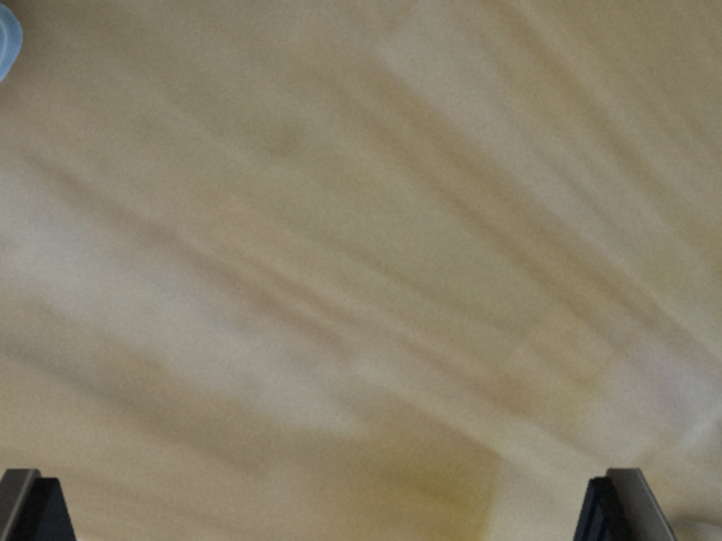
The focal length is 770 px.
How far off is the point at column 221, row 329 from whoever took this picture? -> 27.1 centimetres
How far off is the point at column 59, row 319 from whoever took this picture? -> 24.6 centimetres
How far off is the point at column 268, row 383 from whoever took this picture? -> 29.1 centimetres
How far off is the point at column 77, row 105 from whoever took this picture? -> 21.7 centimetres
